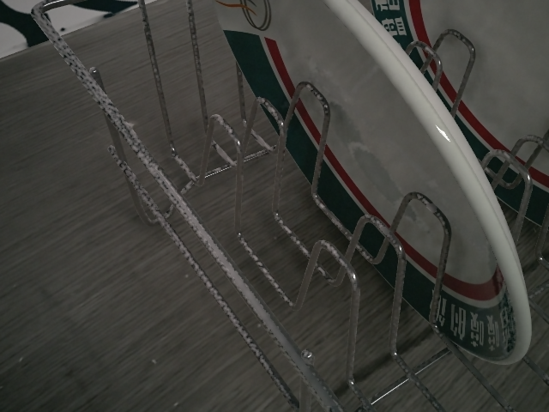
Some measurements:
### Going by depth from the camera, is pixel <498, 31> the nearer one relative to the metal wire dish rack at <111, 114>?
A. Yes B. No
B

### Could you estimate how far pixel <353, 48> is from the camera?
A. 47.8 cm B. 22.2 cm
B

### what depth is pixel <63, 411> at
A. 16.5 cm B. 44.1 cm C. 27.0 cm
C

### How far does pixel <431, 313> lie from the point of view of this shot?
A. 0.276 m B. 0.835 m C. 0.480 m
A

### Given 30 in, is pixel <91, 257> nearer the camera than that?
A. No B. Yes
B

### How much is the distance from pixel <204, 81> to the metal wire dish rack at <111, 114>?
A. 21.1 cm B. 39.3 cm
A

